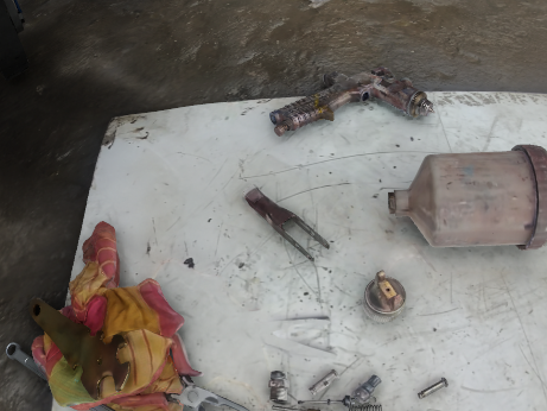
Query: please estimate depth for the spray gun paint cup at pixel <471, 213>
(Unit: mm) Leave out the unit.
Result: 348
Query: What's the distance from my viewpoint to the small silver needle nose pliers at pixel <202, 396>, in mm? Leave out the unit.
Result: 335
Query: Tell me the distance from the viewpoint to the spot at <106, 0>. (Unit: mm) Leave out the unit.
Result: 792
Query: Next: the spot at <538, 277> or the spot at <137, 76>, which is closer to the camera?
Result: spot at <538, 277>
